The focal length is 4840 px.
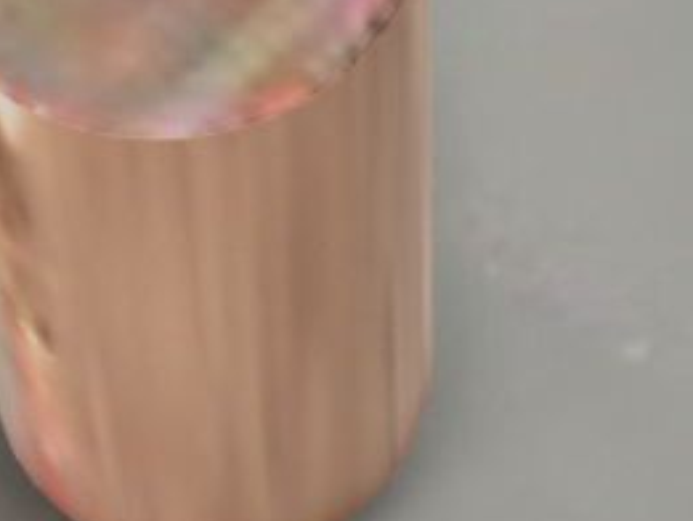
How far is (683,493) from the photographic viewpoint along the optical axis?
479 millimetres

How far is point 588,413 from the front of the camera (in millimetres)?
483

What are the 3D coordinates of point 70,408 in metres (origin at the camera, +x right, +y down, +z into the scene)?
(-0.026, 0.014, 0.449)

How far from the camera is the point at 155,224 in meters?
0.405

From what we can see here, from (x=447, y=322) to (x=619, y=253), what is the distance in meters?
0.019

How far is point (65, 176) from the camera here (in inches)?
15.75

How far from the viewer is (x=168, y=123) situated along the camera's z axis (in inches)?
15.37

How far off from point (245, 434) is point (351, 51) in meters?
0.065

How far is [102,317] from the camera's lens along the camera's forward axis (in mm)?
425

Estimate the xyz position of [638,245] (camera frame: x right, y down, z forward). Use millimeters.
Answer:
(29, -1, 490)

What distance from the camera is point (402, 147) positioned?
418 millimetres

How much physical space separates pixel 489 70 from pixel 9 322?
0.077 m

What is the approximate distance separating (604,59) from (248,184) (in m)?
0.106

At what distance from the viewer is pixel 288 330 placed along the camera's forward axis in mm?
430

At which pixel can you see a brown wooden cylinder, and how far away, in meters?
[208,368], 0.433 meters
